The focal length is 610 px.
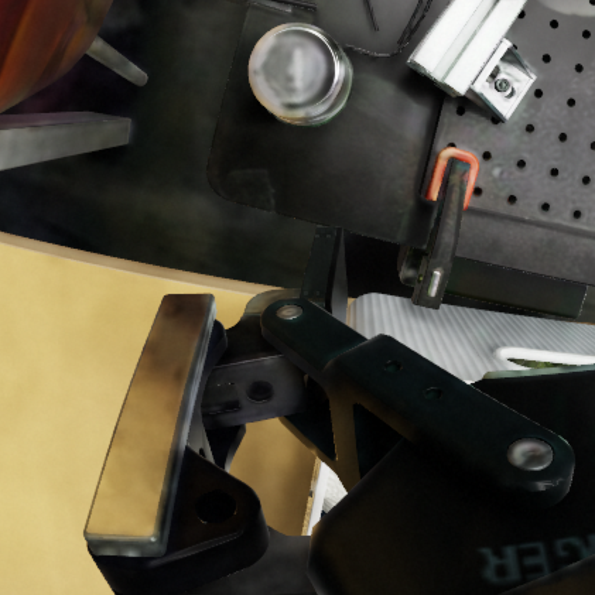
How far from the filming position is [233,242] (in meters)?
1.224

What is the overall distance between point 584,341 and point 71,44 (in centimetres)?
64.4

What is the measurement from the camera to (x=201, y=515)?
0.267 feet

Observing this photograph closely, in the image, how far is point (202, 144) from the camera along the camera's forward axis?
1.168m

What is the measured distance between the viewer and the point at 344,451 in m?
0.108

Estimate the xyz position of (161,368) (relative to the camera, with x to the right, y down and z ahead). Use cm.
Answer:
(-2.2, 1.2, 10.0)

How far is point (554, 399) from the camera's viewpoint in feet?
0.299

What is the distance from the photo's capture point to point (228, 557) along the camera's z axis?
76mm

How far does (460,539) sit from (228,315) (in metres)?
0.401

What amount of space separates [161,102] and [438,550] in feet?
3.885

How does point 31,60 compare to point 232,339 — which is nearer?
point 232,339

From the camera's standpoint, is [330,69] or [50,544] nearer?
[330,69]

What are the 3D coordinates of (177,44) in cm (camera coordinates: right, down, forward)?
(-24.8, -47.5, 110.9)

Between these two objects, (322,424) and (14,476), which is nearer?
(322,424)

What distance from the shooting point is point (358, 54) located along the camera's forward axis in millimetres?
389

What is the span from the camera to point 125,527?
0.072 m

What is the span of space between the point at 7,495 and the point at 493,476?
594mm
